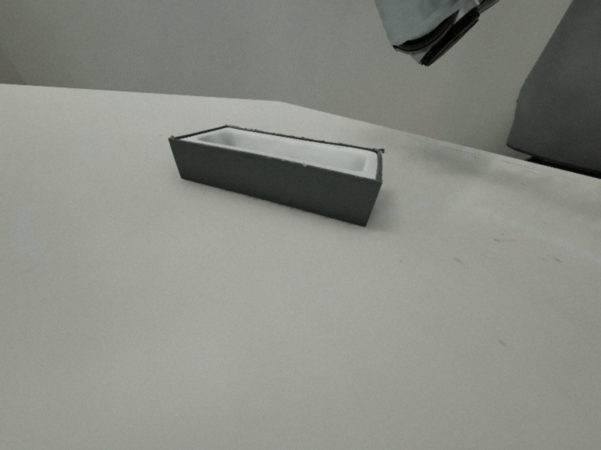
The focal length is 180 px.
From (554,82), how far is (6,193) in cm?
50.1

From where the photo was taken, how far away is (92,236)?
6.4 cm

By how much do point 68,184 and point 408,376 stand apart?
0.16 metres

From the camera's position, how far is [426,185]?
13.0 cm

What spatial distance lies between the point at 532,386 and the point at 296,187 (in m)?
0.09

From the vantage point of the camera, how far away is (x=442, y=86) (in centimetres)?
122.4

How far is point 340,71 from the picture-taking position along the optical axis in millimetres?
966

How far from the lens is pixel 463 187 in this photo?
0.440ft

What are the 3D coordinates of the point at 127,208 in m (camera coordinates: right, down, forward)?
(-0.076, -0.007, 0.079)

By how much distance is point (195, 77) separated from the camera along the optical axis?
0.79 meters

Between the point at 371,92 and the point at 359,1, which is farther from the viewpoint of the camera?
the point at 371,92

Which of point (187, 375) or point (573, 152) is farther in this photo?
point (573, 152)

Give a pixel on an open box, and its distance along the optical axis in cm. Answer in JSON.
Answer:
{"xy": [347, 184], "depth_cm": 7.3}

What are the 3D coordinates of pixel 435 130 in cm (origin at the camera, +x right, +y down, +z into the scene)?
(107.3, -75.6, 142.8)

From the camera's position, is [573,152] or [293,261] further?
[573,152]

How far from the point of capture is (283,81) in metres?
0.91

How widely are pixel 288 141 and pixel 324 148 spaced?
23 millimetres

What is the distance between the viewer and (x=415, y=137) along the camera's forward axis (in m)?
0.30
